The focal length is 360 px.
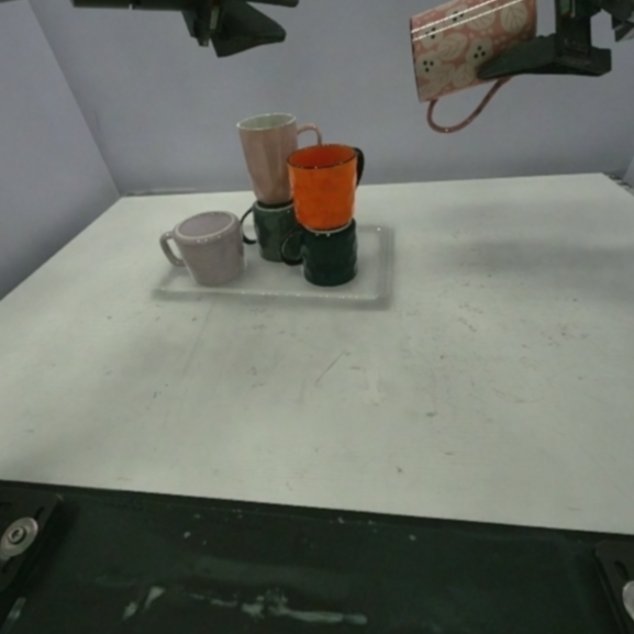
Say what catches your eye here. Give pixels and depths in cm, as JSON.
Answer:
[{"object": "orange mug", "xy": [333, 192], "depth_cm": 45.0}, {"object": "pink faceted mug", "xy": [270, 182], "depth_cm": 52.6}, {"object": "light mauve mug", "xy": [212, 235], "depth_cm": 50.8}, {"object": "pink patterned mug", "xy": [503, 29], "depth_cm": 36.4}, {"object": "dark green mug", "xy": [320, 256], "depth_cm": 50.6}]

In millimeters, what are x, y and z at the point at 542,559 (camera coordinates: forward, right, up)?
(272, 167, -181)

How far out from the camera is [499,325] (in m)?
0.456

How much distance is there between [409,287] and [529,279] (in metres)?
0.168

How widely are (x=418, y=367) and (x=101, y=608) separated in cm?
35.5

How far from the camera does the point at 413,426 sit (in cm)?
36.0

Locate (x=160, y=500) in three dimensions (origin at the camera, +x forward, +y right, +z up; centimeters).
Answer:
(32.2, -14.3, -16.7)

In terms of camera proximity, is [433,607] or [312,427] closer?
[433,607]

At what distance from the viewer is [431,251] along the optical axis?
1.954 ft

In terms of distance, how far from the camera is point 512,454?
0.332m

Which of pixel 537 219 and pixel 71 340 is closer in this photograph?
pixel 71 340

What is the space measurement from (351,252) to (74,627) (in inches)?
18.47

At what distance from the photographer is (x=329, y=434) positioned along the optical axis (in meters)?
0.360

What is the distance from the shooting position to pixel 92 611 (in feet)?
0.860

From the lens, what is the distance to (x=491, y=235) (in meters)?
0.616

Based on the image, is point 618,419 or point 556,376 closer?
point 618,419

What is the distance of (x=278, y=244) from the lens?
22.73 inches

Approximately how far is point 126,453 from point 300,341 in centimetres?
22.8
